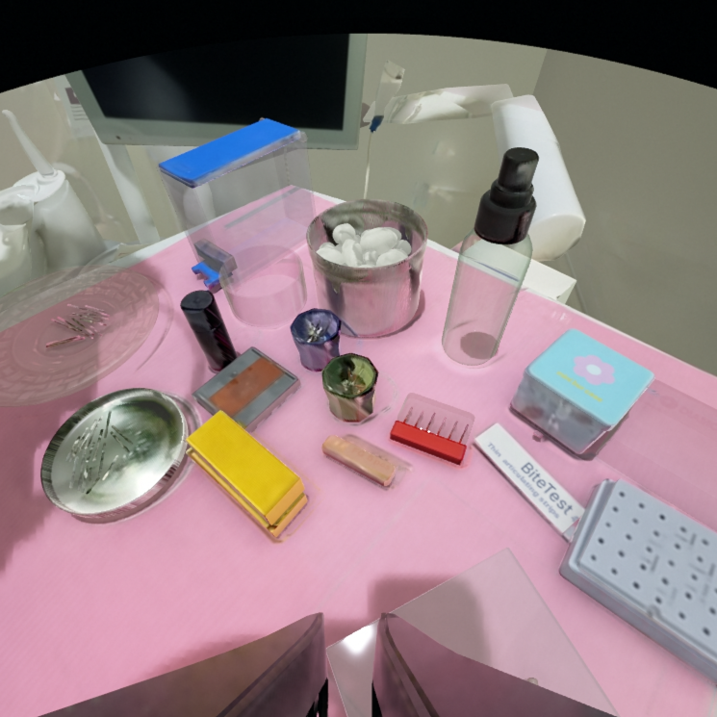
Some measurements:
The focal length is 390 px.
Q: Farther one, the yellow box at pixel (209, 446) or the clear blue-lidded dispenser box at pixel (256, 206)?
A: the clear blue-lidded dispenser box
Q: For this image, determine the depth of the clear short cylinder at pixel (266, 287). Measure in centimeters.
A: about 30.0 cm
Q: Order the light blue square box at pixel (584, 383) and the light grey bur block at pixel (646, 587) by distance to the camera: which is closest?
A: the light grey bur block
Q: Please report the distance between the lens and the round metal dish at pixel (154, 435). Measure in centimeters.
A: about 22.4 cm
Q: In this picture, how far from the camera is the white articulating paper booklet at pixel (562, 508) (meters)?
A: about 0.190 m
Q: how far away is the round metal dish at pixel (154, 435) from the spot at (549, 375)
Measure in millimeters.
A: about 217 mm
